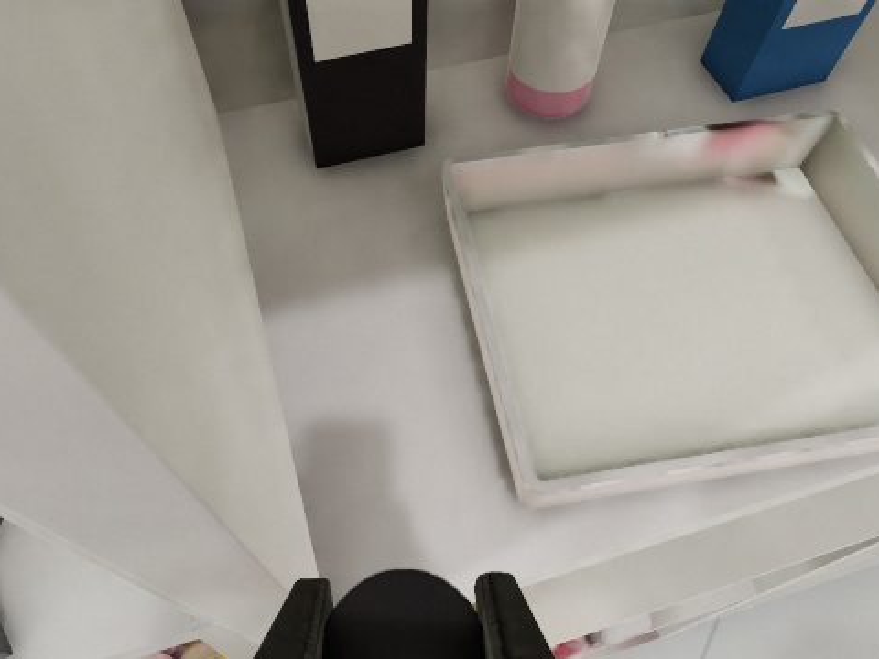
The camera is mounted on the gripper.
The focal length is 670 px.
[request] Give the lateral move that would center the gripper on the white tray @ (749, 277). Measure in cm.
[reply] 17.1 cm right
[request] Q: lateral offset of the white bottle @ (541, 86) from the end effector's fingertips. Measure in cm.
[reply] 7.6 cm right
